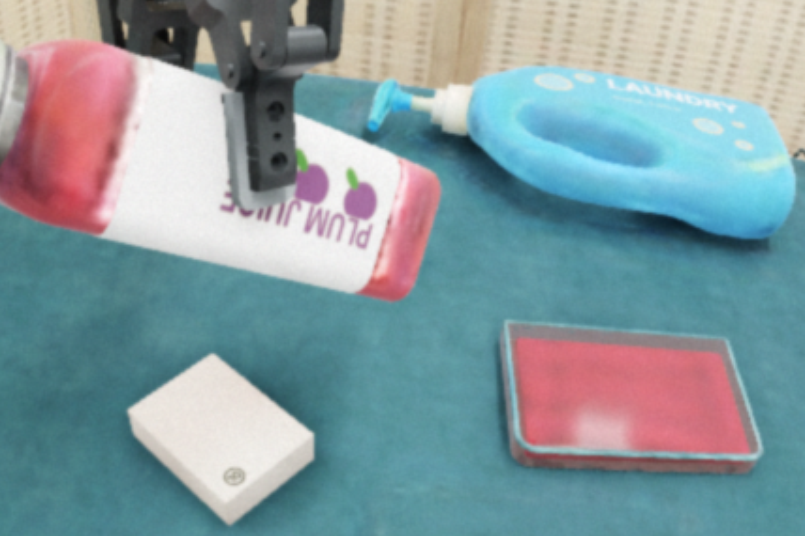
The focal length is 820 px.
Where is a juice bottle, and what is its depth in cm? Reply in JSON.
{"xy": [350, 222], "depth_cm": 29.0}
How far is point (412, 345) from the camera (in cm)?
43.3
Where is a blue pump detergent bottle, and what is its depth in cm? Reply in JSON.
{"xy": [567, 140], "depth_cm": 53.9}
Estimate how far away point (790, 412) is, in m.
0.424
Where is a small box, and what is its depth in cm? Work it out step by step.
Location: (224, 469)
Opposite edges: (177, 477), (262, 393)
Size in pixels = sqrt((262 - 177)**2 + (477 - 393)**2) = 120 px
Real size ~ 5.5 cm
Distance from the camera = focal length * real size / size in pixels = 820 * 5.5 / 120 = 37.6 cm
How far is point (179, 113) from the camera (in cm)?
22.9
